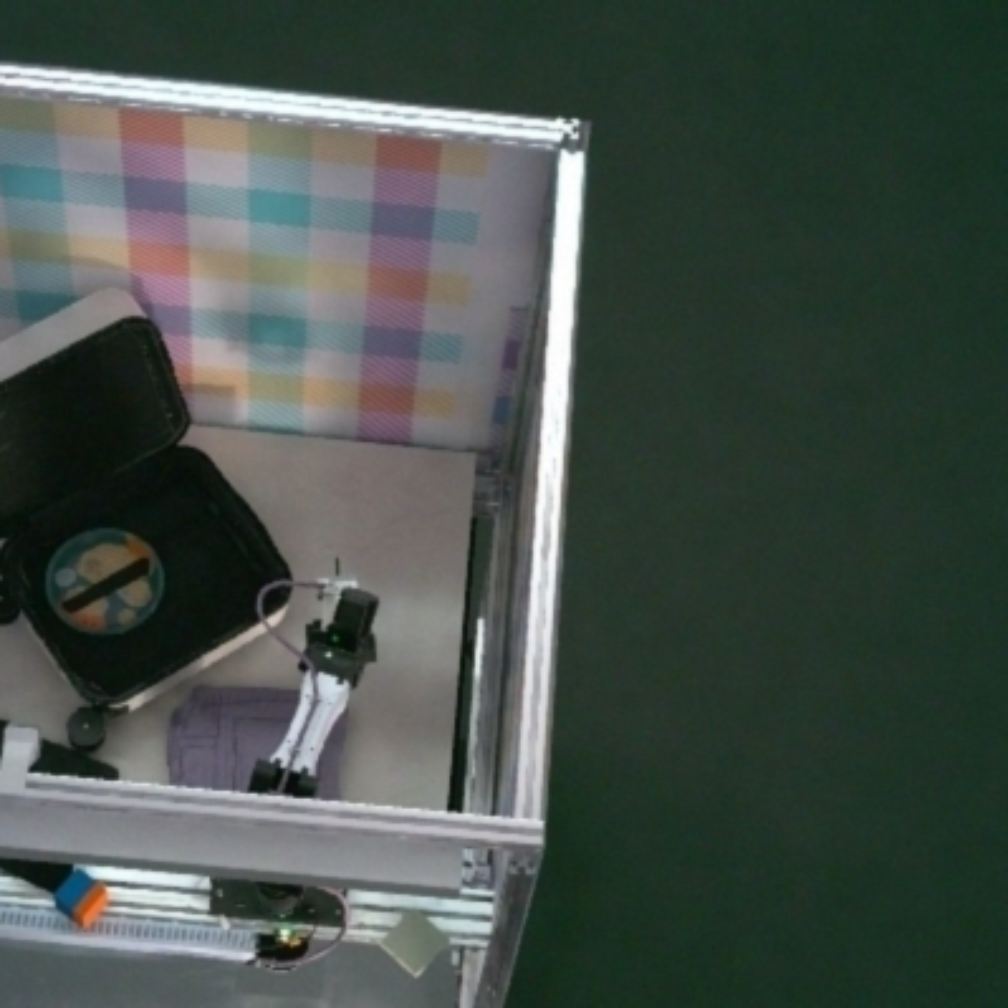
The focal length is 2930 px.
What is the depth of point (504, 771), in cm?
442.8
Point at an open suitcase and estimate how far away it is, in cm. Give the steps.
Location: (6, 433)
Edge pixels: (2, 343), (184, 679)
Span in pixels = √((184 − 2)² + (679 − 343)²) = 382 px
Actual span ≈ 57.0 cm
Depth = focal length × actual span ÷ span in pixels = 2930 × 57.0 ÷ 382 = 437.2 cm
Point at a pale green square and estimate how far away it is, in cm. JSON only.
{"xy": [413, 933], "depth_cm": 431.9}
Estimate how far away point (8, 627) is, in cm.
450.6
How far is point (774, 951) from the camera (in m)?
5.158
